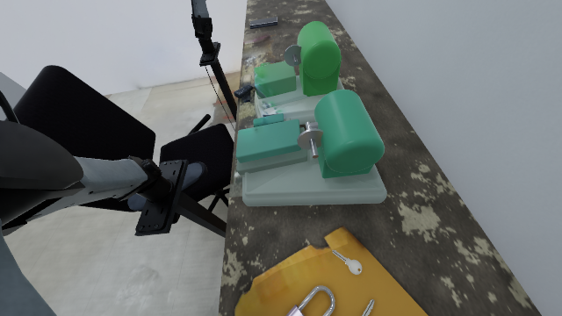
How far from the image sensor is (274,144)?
0.44m

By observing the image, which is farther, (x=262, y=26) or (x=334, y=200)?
(x=262, y=26)

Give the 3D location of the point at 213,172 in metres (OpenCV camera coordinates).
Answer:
(-0.369, 0.080, 0.976)

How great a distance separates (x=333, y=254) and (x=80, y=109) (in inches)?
43.37

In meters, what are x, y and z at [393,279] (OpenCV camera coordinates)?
(0.208, 0.224, 0.328)

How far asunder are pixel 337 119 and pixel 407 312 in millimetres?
350

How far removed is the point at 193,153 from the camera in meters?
1.08

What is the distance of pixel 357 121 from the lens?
309 mm

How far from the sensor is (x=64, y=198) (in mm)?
182

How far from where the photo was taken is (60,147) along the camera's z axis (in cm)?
17.1

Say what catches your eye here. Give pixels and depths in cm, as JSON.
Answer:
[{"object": "black mobile phone", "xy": [270, 22], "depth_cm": 106.5}, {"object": "black office chair", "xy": [206, 192], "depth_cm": 95.0}, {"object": "padlock", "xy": [299, 312], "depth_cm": 30.1}, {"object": "silver key", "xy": [356, 264], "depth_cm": 34.6}, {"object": "green machine", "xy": [351, 177], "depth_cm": 41.7}, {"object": "yellow board", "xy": [320, 268], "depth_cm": 35.1}]

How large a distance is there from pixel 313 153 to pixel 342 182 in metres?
0.13

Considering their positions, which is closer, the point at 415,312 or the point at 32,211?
the point at 32,211

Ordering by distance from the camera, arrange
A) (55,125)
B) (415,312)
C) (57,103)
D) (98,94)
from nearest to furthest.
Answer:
(415,312) → (55,125) → (57,103) → (98,94)

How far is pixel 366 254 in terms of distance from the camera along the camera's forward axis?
1.164 ft

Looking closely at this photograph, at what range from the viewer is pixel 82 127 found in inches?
28.18

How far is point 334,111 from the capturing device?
1.112ft

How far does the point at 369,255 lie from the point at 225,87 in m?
1.10
